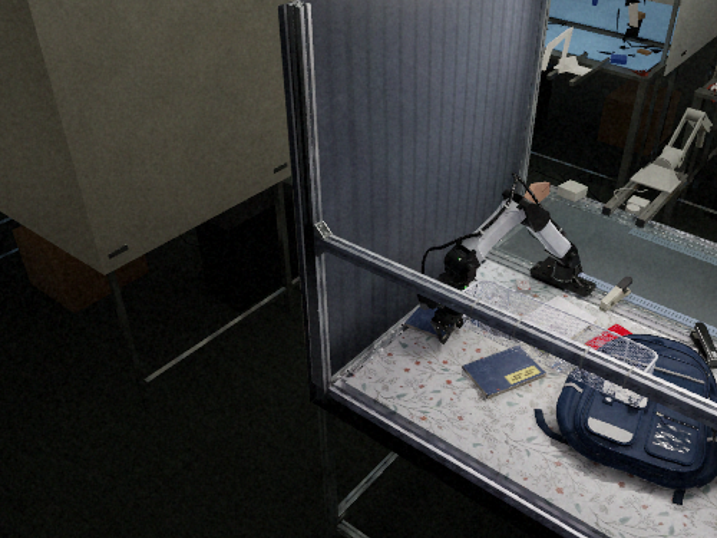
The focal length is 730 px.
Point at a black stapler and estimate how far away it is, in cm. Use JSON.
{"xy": [703, 346], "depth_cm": 200.8}
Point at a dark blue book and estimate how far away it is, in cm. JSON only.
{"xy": [521, 367], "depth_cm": 194.4}
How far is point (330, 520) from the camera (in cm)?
225.8
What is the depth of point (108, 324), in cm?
321.2
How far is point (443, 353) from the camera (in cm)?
199.8
